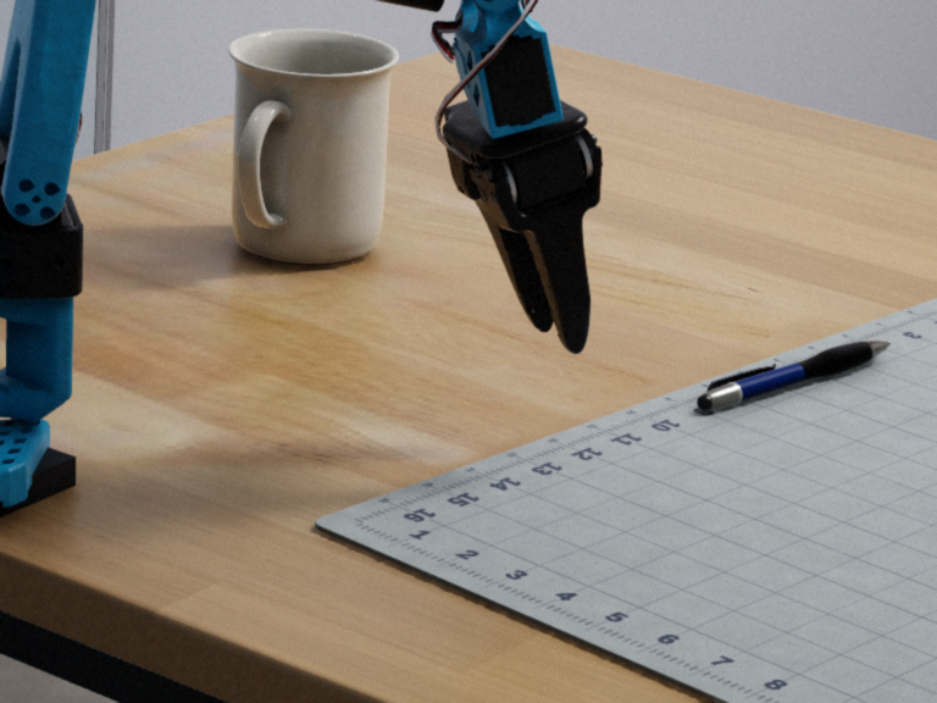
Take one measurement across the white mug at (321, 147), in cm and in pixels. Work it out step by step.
Real size ≈ 7.3 cm
Edges: (233, 147), (386, 147)
Size in pixels = 386 − 233 = 153 px
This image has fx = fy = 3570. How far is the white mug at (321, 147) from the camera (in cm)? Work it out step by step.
Distance from the camera = focal length × real size / size in pixels = 3570 × 7.3 / 153 = 170.3 cm
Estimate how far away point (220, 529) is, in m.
1.40
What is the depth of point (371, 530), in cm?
140.3
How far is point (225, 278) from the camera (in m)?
1.68
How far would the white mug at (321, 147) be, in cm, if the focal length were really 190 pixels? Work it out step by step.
Distance from the camera = focal length × real size / size in pixels = 190 × 7.3 / 153 = 9.1 cm
